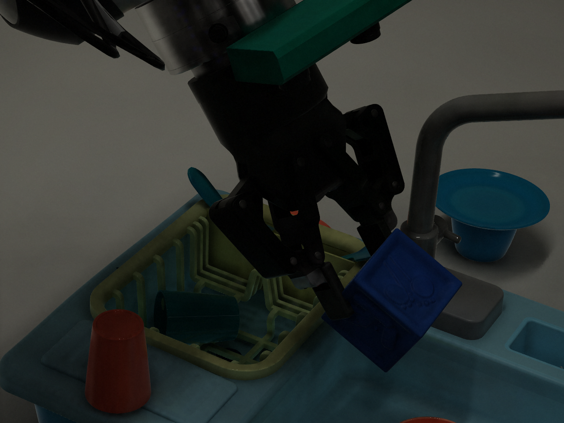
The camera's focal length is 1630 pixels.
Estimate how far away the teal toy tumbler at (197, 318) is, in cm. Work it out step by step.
Real span ≈ 6.4 cm
Opposite edges: (153, 315), (239, 322)
Apparent span = √((239 - 153)² + (322 - 315)²) = 86 px
Distance from the camera = focal length · real span / apparent span = 1630 · 6.4 / 86 = 121.3 cm
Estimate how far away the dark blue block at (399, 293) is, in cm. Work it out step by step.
Real span ≈ 7.4 cm
Opposite edges: (354, 346), (431, 256)
Apparent span = √((431 - 354)² + (346 - 256)²) = 118 px
Distance from the camera = focal length · real span / apparent span = 1630 · 7.4 / 118 = 102.2 cm
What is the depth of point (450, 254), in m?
1.343
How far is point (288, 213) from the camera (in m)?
1.010
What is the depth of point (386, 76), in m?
1.599
